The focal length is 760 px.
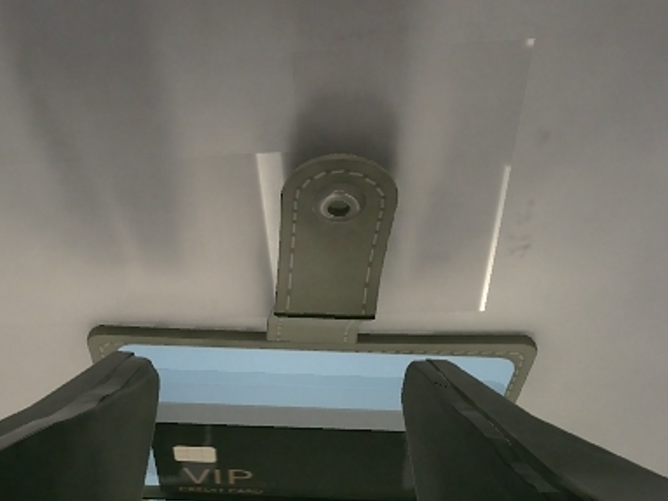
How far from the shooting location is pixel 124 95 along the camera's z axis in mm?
128

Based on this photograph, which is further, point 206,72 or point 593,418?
point 593,418

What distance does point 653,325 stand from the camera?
0.180 m

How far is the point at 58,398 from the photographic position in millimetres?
109

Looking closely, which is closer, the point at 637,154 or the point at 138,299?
the point at 637,154

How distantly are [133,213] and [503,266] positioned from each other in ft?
0.256

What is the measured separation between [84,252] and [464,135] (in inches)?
3.21

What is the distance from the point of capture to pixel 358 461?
0.698ft

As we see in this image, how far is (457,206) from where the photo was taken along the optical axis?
0.493 ft

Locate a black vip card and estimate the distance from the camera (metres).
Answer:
(340, 477), 0.220 metres

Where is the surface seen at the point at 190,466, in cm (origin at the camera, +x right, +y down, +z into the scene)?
(-4.1, 6.2, 21.4)

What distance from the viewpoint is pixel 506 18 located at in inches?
4.74

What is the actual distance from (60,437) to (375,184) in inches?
2.62

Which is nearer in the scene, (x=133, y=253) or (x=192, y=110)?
(x=192, y=110)

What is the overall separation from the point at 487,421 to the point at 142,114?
0.077m

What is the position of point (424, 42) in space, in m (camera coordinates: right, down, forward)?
(0.015, -0.033, 0.123)

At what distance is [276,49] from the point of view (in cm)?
12.3

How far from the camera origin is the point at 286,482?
0.728 ft
